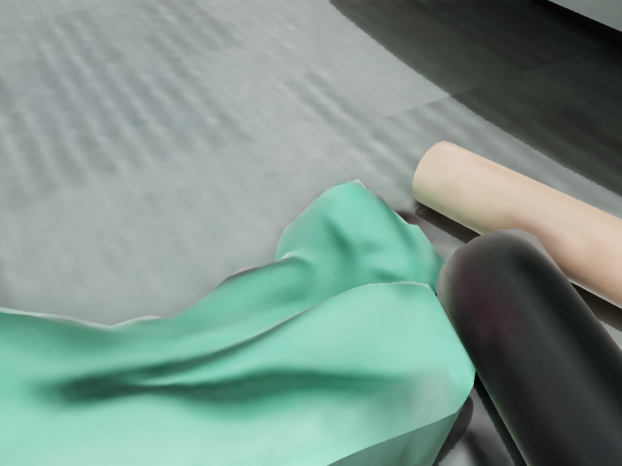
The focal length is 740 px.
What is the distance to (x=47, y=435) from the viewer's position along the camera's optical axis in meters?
0.14

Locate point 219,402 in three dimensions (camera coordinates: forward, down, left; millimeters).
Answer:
(144, 33, 18)

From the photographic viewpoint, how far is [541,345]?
14.7 cm

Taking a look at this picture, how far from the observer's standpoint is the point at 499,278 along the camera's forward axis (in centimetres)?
16.1

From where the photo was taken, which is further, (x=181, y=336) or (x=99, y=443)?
(x=181, y=336)

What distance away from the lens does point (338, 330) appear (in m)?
0.15

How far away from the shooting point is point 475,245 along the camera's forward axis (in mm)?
170

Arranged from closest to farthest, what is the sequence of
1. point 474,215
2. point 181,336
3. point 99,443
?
point 99,443 < point 181,336 < point 474,215

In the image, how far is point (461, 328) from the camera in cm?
16.7

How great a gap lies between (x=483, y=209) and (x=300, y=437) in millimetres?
88

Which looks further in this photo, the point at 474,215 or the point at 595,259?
the point at 474,215

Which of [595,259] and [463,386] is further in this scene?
[595,259]

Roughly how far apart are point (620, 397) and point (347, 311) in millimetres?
55

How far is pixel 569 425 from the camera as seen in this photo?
13.5cm

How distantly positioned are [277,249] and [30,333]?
7.0 centimetres

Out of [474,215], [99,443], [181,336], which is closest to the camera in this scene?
[99,443]

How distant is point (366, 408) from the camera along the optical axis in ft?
0.46

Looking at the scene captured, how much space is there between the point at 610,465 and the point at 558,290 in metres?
0.04

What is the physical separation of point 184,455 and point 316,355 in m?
0.03

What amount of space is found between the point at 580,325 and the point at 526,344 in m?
0.01

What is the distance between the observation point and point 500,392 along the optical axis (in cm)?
15.1

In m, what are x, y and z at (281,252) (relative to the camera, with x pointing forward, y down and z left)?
(0.198, 0.005, 0.008)

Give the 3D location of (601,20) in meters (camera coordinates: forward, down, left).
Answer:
(0.206, -0.059, -0.081)
